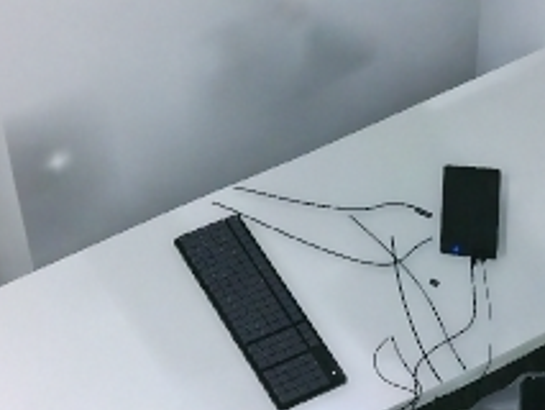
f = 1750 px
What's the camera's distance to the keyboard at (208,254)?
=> 3.25 metres
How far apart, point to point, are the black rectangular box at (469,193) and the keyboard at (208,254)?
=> 0.51 metres
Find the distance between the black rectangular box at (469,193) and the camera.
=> 3.31 metres
